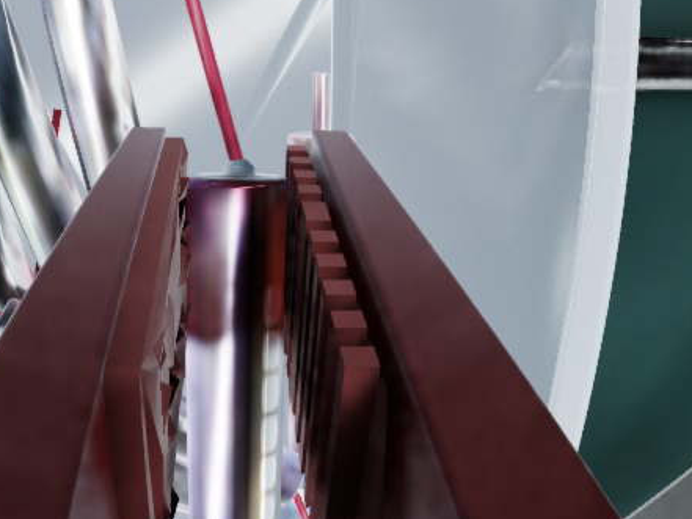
Q1. Is the distance from the camera to the point at [68, 171] smaller than the distance from the camera to the point at [662, 449]?
A1. Yes

Q2. Camera distance of the point at [225, 427]? Answer in m. Round it.
A2. ~0.07 metres

Q3. If I'm looking through this camera, how far away is the silver cylinder at [229, 308]? Answer in m. Round it.
A3. ~0.07 metres

Q4. Which of the point at [156, 130] and the point at [58, 7] is the camera farther from?
A4. The point at [58, 7]

Q5. how far away is the point at [684, 239] from the camera in this shot
Answer in m. Round it.
A5. ~0.14 metres

